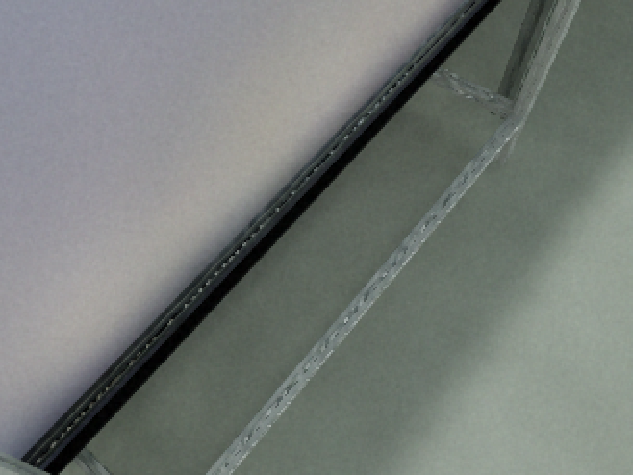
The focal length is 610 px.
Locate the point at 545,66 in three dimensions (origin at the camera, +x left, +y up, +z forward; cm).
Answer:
(-44.5, 34.0, 131.2)

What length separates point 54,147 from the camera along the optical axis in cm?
34.0

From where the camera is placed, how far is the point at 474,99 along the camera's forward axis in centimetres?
149.5

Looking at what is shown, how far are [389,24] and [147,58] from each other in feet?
1.12

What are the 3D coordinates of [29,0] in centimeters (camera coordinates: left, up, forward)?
(13.8, 11.4, 27.7)

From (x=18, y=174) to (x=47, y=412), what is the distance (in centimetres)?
25.6

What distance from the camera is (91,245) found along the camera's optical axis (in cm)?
41.9

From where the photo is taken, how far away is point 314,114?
0.61 metres

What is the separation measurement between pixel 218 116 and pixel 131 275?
5.84 inches

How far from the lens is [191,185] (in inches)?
19.28

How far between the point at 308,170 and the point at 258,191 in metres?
0.08

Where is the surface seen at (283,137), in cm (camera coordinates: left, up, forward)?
(3.3, 9.5, 58.2)

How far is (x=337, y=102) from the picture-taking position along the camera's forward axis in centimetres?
64.2

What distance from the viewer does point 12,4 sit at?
0.887 feet

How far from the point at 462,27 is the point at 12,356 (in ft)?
2.29

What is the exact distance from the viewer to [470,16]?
84.3cm

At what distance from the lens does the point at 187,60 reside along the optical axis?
0.40m

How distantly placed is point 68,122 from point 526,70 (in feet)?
4.48

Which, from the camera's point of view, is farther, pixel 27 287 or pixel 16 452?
pixel 16 452
